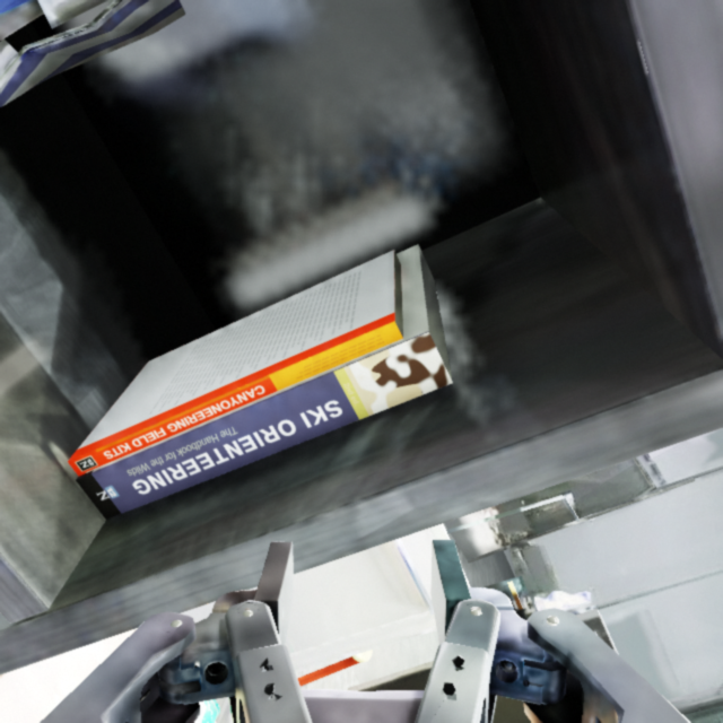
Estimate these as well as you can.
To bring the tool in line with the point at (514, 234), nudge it right.
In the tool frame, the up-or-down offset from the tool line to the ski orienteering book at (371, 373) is 4 centimetres up.
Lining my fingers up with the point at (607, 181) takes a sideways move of 12 centimetres to the right.
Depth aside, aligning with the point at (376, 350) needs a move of 1 centimetre to the right and 5 centimetres up.
